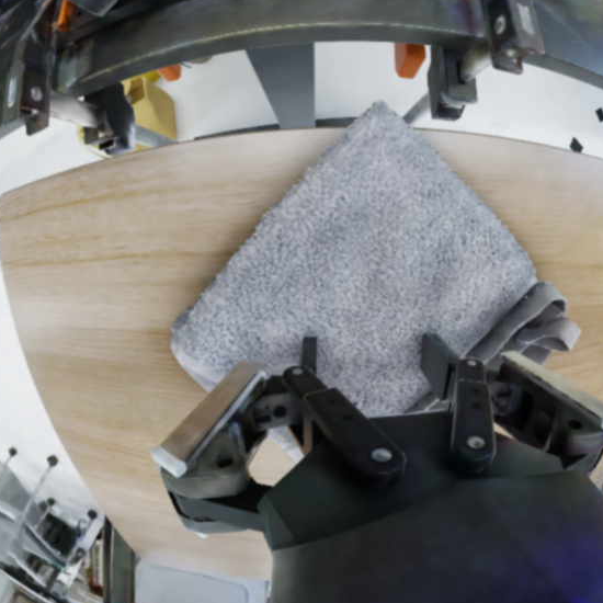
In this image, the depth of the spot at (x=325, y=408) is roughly 9.0 cm.
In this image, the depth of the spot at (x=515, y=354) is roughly 11.1 cm.
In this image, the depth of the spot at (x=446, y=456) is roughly 7.2 cm.
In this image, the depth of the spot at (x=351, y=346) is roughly 16.6 cm.
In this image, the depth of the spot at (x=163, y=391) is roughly 19.6 cm.
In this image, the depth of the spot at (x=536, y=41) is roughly 7.8 cm.
